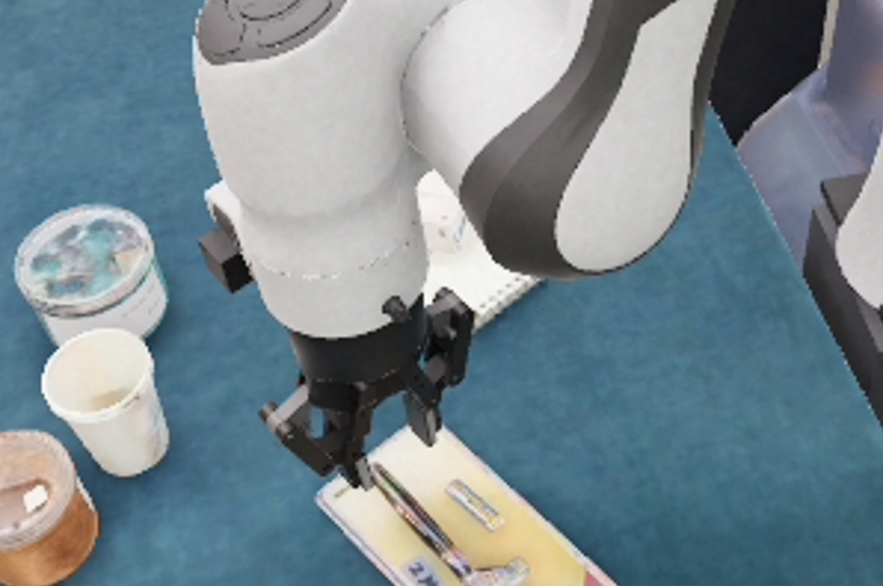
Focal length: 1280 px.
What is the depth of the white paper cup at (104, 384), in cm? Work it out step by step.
True span: about 10.1 cm
Edge pixels: (68, 341), (162, 452)
Apparent span = sqrt((162 - 68)^2 + (452 - 341)^2) = 145 px
Distance = focal length * true span / apparent span = 1280 * 10.1 / 145 = 89.2 cm
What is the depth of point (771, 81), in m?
1.323
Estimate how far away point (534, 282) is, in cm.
93.0
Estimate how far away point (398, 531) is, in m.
0.820
